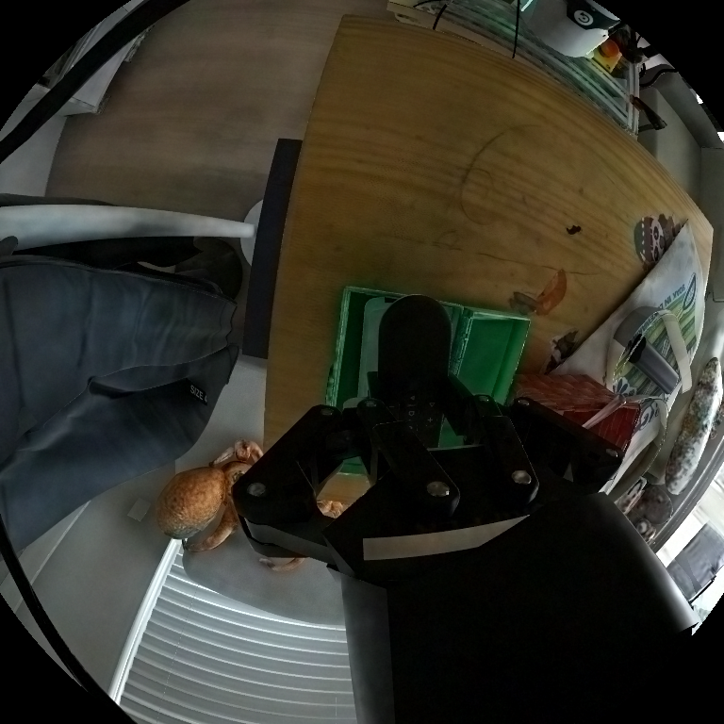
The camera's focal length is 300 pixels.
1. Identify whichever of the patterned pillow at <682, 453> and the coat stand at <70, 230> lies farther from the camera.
patterned pillow
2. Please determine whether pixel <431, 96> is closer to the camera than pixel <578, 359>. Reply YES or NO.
YES
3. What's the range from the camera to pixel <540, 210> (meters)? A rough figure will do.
0.21
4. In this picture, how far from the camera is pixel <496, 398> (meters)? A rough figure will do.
0.24
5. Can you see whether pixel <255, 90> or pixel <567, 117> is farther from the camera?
pixel <255, 90>
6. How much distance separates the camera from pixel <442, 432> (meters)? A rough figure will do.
0.27
